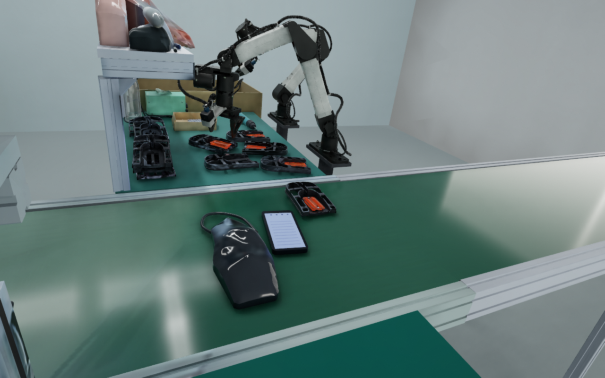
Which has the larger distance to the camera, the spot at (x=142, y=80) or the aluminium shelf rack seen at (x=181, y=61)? spot at (x=142, y=80)
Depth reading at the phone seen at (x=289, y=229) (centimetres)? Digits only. 82.9
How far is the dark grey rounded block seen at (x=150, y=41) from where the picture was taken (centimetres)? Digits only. 80.1
